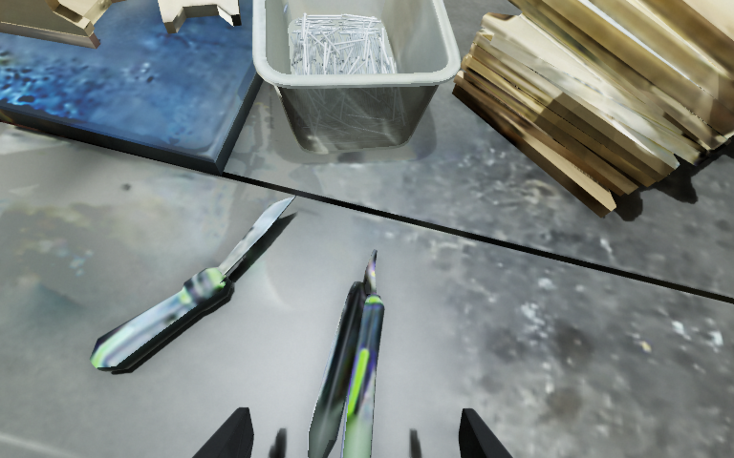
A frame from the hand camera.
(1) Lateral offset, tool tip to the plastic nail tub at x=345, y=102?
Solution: 1.0 centimetres left.
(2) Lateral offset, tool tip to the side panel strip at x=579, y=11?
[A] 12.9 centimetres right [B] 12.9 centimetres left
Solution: A
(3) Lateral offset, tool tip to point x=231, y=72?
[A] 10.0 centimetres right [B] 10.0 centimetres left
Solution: B
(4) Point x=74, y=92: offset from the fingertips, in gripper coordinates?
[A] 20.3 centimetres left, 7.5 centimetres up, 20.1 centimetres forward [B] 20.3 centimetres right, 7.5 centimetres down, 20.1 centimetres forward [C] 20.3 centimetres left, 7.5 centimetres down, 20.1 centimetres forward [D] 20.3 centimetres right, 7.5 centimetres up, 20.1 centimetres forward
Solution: A
